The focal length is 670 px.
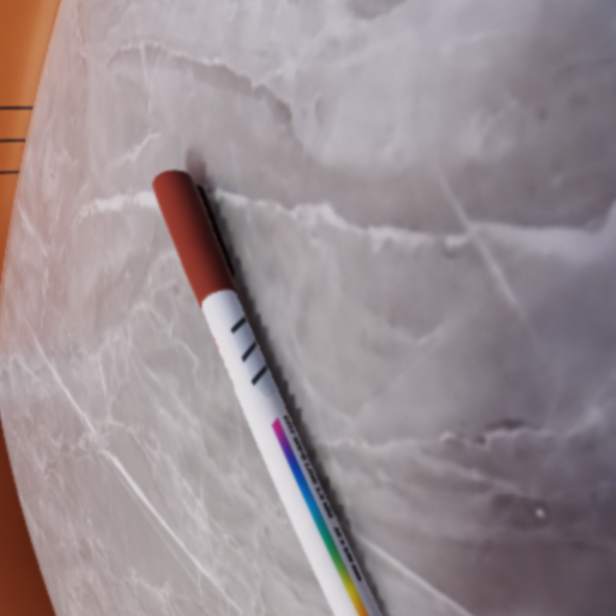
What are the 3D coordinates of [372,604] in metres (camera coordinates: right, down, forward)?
(0.014, 0.069, 0.145)

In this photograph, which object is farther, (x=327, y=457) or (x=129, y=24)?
(x=129, y=24)

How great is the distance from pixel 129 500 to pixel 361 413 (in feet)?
0.628

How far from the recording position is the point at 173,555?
0.844 feet

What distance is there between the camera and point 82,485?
372 mm

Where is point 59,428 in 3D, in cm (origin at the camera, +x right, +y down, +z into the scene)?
(-15.9, 7.7, 40.6)

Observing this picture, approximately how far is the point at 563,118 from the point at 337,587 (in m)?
0.111

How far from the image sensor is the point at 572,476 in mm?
100

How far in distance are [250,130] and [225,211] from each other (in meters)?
0.026

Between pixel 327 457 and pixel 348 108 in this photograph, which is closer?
pixel 348 108

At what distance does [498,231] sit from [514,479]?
0.140 feet

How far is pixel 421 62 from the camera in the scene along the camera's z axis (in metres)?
0.117

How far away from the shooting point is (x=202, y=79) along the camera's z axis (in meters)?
0.191

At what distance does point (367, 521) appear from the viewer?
147mm

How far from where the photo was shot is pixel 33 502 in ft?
1.841

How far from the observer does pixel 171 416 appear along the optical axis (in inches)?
9.28
